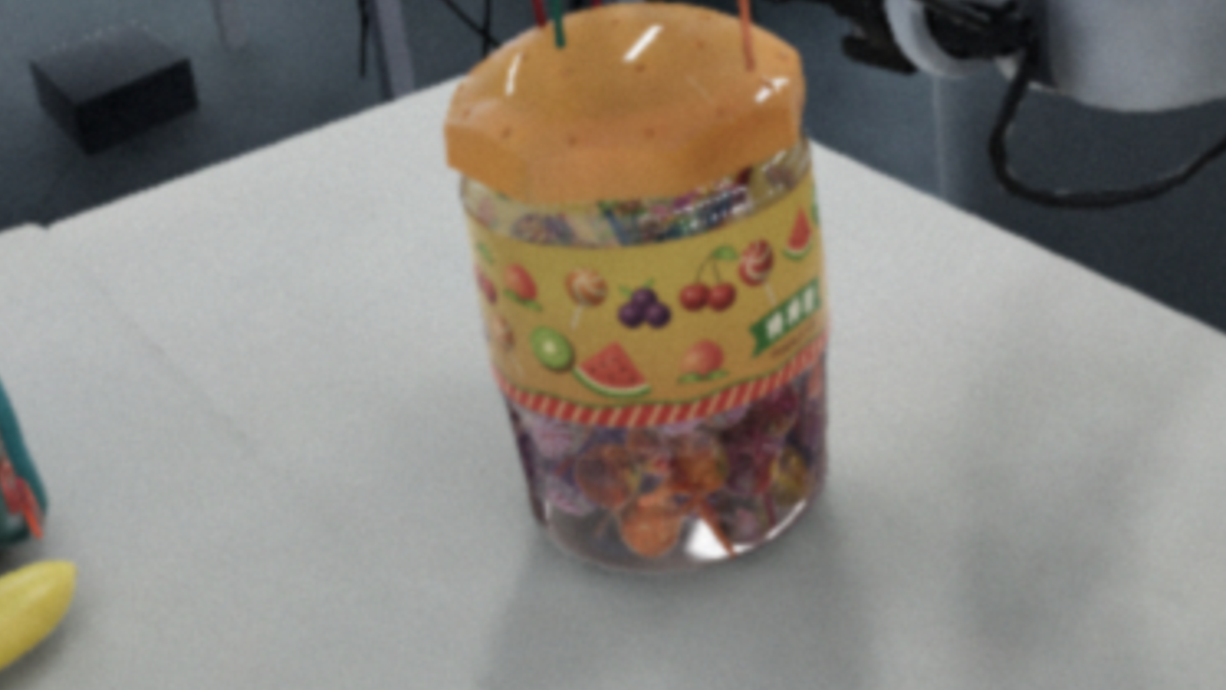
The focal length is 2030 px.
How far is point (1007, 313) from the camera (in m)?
1.038
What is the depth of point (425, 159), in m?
1.291
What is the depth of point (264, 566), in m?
0.893
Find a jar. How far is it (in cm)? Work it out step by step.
Location: (724, 451)
Endpoints: (496, 385), (828, 337)
Span in pixels = √((828 − 496)² + (385 − 337)²) = 335 px
Physical span ≈ 14.0 cm
Depth = focal length × physical span ÷ span in pixels = 2030 × 14.0 ÷ 335 = 84.8 cm
